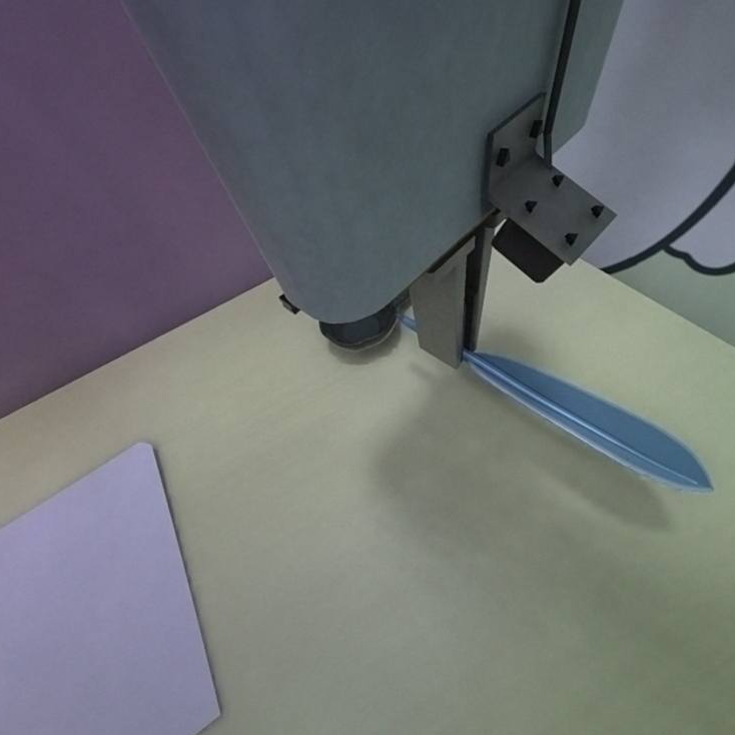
Prompt: How distant is the spot at pixel (283,585) from the blue quill pen @ (635,446)?
a) 9.8 cm
b) 4.7 cm
c) 43.2 cm
d) 20.6 cm
Response: d) 20.6 cm

Prompt: the blue quill pen @ (635,446) vs the spot at pixel (132,657), which is further away
a) the blue quill pen @ (635,446)
b) the spot at pixel (132,657)
Response: b) the spot at pixel (132,657)

Prompt: How far is the spot at pixel (283,585) from where the picture was taken?
a) 30.0 cm
b) 20.7 cm
Response: b) 20.7 cm

Prompt: What's the depth to the spot at pixel (202,110)?
a) 3.0 cm
b) 6.5 cm
Response: b) 6.5 cm

Prompt: i need the depth for the spot at pixel (733,453)
a) 10.5 cm
b) 20.4 cm
Response: b) 20.4 cm

Prompt: Find the distance between the spot at pixel (354,420) and the camera.
a) 14.1 cm
b) 26.1 cm
c) 89.5 cm
d) 48.3 cm
Response: b) 26.1 cm

Prompt: Tell me the distance between the camera and the spot at pixel (714,359).
a) 35.3 cm
b) 23.6 cm
Response: b) 23.6 cm

Prompt: I want to know how far the spot at pixel (84,711) is from the camera.
a) 13.4 cm
b) 18.8 cm
c) 26.4 cm
d) 9.5 cm
Response: b) 18.8 cm

